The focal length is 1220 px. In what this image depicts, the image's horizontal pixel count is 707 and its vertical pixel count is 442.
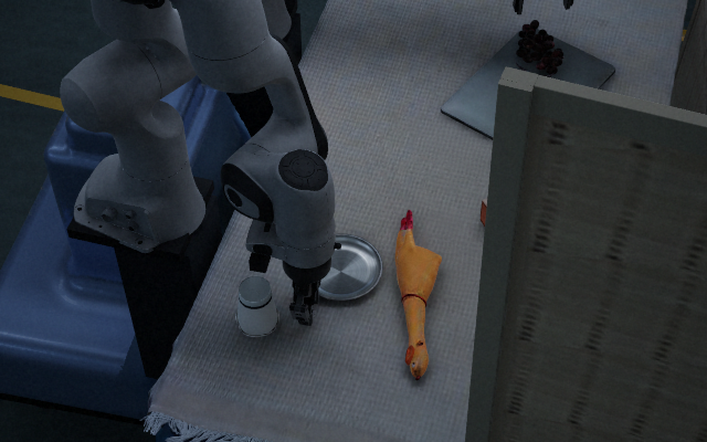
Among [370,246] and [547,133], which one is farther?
[370,246]

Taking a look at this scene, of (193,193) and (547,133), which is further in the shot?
(193,193)

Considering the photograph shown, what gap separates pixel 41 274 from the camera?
8.495 ft

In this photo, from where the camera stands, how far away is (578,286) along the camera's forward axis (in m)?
1.178

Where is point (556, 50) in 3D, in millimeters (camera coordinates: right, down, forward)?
(385, -324, 2322)

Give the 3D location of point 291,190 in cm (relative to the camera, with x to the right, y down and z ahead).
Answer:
(-8.6, -4.2, 169.2)

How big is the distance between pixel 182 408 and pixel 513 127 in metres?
1.008

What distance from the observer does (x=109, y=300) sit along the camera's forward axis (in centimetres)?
253.8

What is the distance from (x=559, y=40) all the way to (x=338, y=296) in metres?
0.746

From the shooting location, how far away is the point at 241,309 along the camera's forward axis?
1933 millimetres

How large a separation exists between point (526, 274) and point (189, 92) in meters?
1.234

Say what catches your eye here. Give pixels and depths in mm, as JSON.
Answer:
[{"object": "dark red grapes", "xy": [528, 41], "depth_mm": 2312}, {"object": "orange rubber chicken", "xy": [409, 260], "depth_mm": 1989}, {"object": "white cup", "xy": [259, 314], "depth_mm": 1924}]

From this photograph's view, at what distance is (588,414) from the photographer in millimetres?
1340

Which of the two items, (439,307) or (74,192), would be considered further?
(74,192)

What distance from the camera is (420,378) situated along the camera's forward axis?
1909 millimetres

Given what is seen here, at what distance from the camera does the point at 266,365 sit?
1.925 metres

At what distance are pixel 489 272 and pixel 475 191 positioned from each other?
3.203ft

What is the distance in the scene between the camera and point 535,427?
1.399 m
